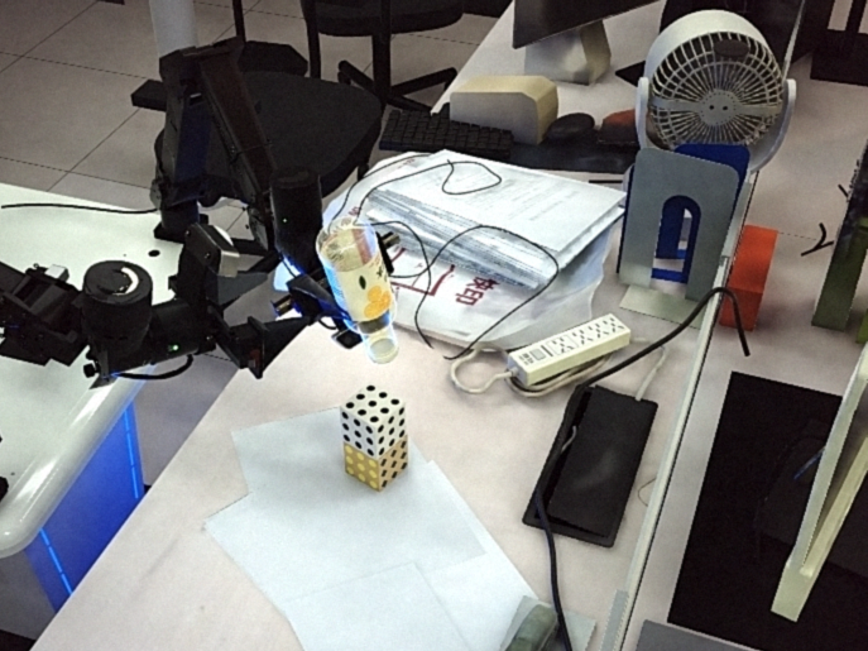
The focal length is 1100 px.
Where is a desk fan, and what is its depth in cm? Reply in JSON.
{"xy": [724, 60], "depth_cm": 165.8}
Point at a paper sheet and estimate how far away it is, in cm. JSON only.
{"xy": [373, 628], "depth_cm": 121.8}
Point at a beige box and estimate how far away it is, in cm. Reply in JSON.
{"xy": [527, 119], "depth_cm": 194.4}
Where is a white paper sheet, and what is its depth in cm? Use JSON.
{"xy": [335, 546], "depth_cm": 130.8}
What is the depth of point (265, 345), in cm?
111.0
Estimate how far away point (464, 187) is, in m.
1.730
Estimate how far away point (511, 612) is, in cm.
123.2
